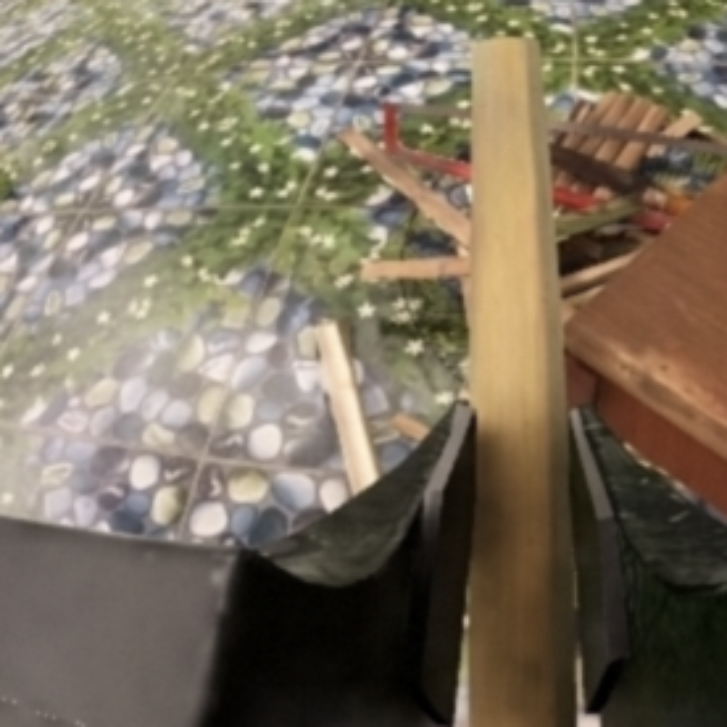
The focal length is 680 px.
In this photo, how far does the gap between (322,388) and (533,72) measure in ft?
1.907

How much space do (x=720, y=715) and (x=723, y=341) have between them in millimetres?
280

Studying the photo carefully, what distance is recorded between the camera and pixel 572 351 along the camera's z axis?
12.21 inches

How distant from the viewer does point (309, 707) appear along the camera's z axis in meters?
0.046

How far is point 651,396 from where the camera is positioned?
280 millimetres

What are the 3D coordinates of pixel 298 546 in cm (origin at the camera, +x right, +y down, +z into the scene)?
(-0.8, 2.2, 7.9)

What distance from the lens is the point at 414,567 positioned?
89 millimetres

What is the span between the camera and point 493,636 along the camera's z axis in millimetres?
130

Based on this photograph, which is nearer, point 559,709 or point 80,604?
point 80,604

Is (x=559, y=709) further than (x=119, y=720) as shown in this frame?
Yes

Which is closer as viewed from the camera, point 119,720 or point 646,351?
point 119,720

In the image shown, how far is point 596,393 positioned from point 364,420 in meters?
0.424

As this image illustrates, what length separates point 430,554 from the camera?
0.089 metres

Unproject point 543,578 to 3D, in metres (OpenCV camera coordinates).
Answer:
(0.036, 0.045, 0.132)

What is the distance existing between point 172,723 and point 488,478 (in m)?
0.119

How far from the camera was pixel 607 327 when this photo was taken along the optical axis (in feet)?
0.970

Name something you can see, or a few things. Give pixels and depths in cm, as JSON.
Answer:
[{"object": "light brown slat", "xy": [462, 269], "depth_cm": 73.5}, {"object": "red bow saw", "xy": [401, 151], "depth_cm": 87.7}, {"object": "pale yellow strip", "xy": [504, 612], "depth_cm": 13.1}]

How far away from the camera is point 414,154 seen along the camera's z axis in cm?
86.9
